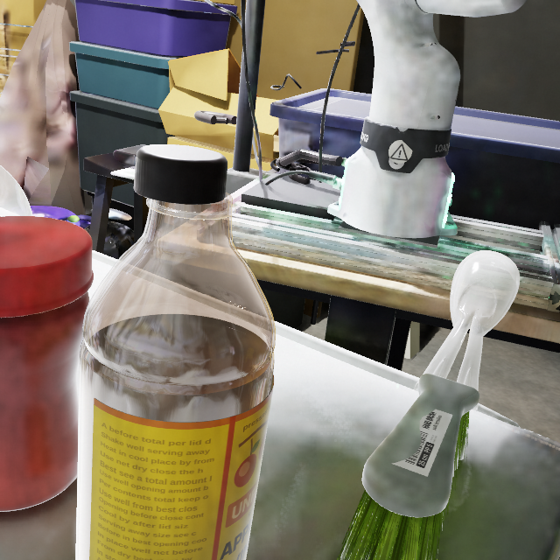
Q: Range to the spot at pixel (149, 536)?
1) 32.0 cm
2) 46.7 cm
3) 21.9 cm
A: 3
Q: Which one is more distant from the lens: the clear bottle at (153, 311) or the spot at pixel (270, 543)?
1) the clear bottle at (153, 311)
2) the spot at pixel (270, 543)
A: 2
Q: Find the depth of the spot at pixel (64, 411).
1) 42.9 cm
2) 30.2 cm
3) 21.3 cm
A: 2
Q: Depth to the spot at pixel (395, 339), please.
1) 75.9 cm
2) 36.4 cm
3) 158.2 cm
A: 3
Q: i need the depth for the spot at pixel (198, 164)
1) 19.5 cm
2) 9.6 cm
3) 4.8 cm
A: 1
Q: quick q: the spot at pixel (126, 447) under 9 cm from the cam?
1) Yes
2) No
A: 2
